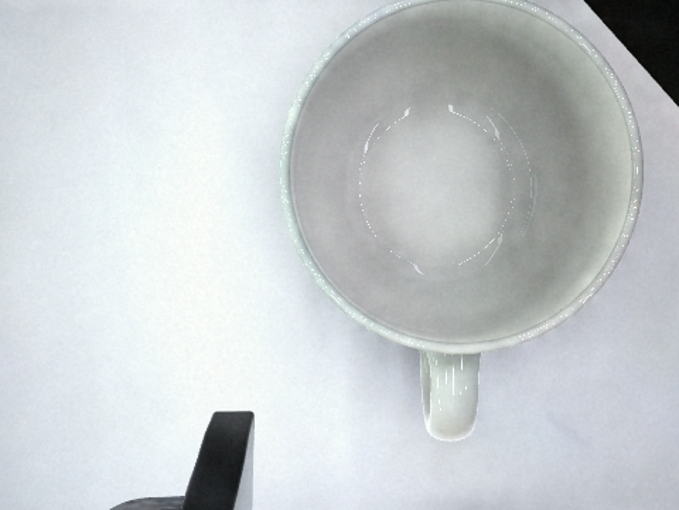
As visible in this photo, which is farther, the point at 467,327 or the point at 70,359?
the point at 70,359

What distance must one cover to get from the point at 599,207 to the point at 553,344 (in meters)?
0.08

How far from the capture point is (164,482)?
1.236 ft

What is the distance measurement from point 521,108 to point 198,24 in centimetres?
14.2

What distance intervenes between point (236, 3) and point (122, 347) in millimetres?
157

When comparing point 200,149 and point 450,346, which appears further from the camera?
point 200,149

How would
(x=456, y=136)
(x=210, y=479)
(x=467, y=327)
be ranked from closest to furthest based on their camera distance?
(x=210, y=479) → (x=467, y=327) → (x=456, y=136)

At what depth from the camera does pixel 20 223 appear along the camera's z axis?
376mm

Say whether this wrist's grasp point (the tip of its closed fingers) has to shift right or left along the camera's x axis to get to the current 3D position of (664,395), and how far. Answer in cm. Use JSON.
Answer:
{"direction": "right", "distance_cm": 11.1}

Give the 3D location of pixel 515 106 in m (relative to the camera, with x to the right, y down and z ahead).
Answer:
(0.071, -0.060, 0.354)

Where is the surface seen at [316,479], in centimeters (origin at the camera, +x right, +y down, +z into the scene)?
(-1.0, 9.7, 37.6)

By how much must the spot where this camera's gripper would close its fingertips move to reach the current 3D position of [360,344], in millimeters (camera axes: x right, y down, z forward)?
(-18, 4, 207)

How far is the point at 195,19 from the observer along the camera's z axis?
37.4cm

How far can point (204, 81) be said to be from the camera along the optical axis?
0.38 m

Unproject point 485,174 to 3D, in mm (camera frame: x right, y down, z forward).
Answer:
(61, -34, 365)

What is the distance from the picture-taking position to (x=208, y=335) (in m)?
0.38

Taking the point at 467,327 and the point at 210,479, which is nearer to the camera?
the point at 210,479

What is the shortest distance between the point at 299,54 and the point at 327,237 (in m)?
0.09

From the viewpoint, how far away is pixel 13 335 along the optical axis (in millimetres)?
377

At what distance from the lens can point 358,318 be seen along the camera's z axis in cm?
28.5

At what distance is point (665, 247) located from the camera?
0.37m

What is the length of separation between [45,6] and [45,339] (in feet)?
0.47

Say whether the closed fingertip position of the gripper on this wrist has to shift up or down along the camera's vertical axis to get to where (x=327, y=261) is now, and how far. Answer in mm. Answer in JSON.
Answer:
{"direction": "up", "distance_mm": 33}

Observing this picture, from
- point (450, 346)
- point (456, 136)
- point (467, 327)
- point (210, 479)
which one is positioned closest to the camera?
point (210, 479)

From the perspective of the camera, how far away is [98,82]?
0.38 metres

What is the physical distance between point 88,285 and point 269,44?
0.13 m

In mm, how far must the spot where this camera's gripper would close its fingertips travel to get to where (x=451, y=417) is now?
135
